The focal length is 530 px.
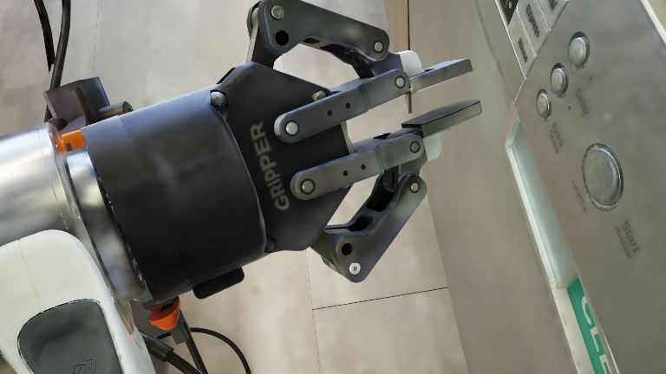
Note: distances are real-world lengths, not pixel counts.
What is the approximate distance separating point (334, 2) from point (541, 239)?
1096 millimetres

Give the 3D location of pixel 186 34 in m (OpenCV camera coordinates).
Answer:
(-0.352, -0.369, 1.272)

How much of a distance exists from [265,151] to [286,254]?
0.80 meters

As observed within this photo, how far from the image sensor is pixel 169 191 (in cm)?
18.1

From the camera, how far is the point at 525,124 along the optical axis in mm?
235

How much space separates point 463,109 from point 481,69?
0.393 feet

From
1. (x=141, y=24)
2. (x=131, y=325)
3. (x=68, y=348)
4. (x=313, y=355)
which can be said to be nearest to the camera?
(x=68, y=348)

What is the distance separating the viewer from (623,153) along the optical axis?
6.62 inches

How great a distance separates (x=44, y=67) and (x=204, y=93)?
1289mm

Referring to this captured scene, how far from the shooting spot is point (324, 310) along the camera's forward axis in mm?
947

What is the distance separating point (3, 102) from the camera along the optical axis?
126.0 cm

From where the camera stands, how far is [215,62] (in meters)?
1.22

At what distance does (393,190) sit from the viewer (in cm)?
25.8

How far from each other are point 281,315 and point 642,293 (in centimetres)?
83.1

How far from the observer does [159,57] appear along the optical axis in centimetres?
125.2

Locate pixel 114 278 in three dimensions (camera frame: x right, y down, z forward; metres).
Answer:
(-0.076, 0.032, 0.185)

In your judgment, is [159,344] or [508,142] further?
[508,142]

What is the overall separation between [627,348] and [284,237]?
13.5cm

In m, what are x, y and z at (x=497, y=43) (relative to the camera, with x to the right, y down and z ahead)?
(0.079, -0.069, 0.254)

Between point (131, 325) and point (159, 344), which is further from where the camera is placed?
point (159, 344)

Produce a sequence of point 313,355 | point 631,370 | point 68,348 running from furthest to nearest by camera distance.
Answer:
1. point 313,355
2. point 631,370
3. point 68,348

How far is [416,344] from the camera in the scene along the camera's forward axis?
90.1 centimetres

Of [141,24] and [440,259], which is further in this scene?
[141,24]
